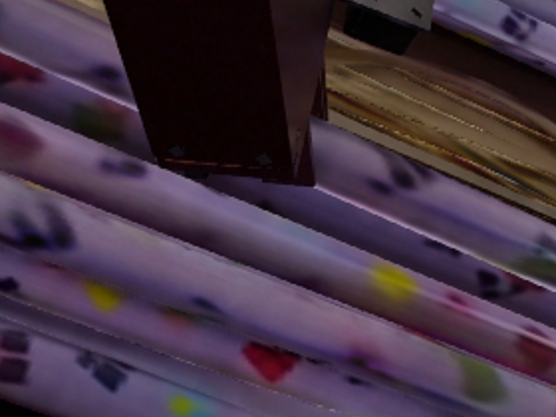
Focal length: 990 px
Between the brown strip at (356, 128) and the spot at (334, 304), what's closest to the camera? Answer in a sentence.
The nearer one is the spot at (334, 304).
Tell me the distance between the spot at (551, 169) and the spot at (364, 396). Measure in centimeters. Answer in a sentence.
They're about 21.8 cm apart.
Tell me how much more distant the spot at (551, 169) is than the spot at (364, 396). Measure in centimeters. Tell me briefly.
Roughly 14.4 cm farther from the camera.
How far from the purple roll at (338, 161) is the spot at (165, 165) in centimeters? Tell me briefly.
About 11.6 cm apart.
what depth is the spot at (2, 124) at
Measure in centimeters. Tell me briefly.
Approximately 41.3 cm.
